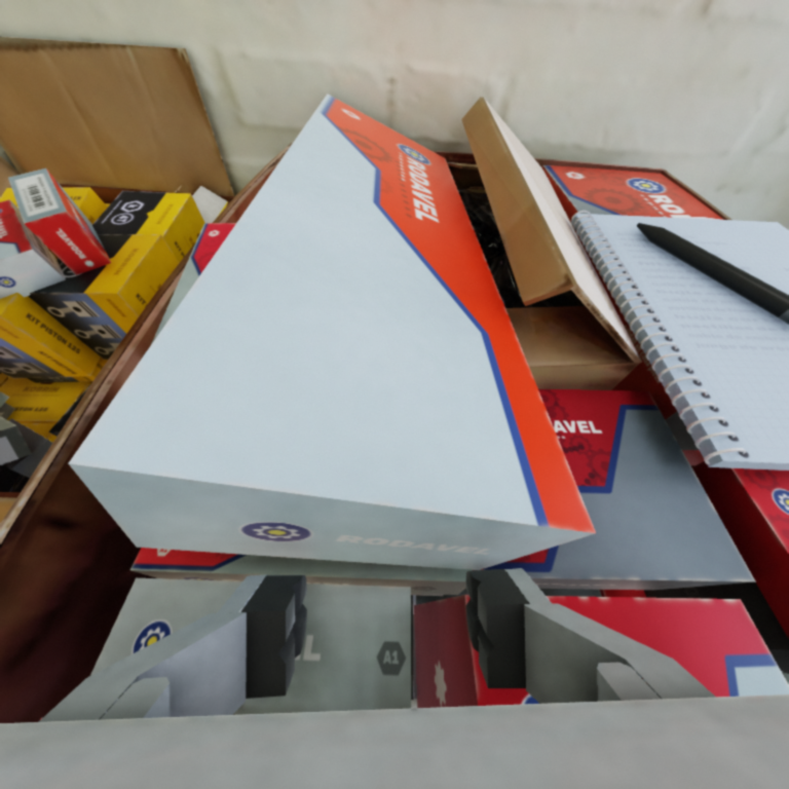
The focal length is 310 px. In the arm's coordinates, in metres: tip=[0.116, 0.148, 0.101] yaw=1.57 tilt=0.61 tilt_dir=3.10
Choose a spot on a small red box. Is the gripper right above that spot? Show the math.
Small red box: at (87, 249)
Where the gripper would land: (383, 604)
Gap right in the picture ≈ -0.208 m
Gap up in the picture ≈ 0.210 m
Picture right, in the arm's axes = (cos(yaw), sin(yaw)) = (cos(1.57), sin(1.57)) = (0.001, 1.000)
Picture up, in the arm's axes = (-sin(yaw), cos(yaw)) = (-1.000, 0.001)
Move = gap right * picture right + gap up * picture up = -0.208 * (0.001, 1.000) + 0.210 * (-1.000, 0.001) = (-0.210, -0.208) m
New position = tip + move = (0.116, 0.148) + (-0.210, -0.208) = (-0.094, -0.060) m
Length of the move = sqrt((-0.210)^2 + (-0.208)^2) = 0.296 m
Lined up (within 0.02 m)? 0.296 >= 0.02, so no
